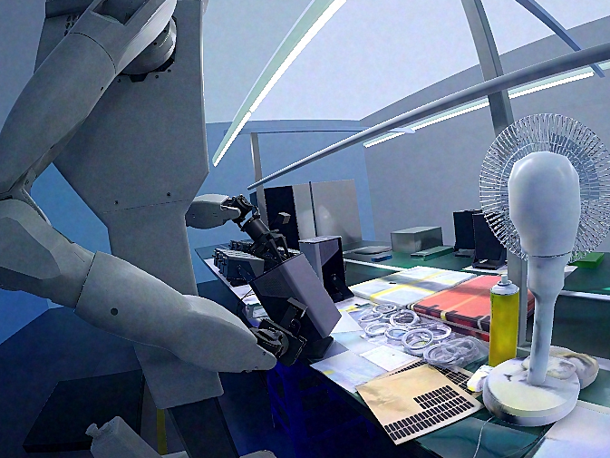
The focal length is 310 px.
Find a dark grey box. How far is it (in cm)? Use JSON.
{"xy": [239, 270], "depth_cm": 173.1}
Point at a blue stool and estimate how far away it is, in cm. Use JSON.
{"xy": [294, 375], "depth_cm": 110.1}
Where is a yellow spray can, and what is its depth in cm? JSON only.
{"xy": [505, 312], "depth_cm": 54.6}
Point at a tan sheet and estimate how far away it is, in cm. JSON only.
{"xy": [396, 417], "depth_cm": 48.5}
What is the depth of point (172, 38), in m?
0.488
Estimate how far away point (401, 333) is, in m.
0.855
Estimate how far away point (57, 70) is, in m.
0.259
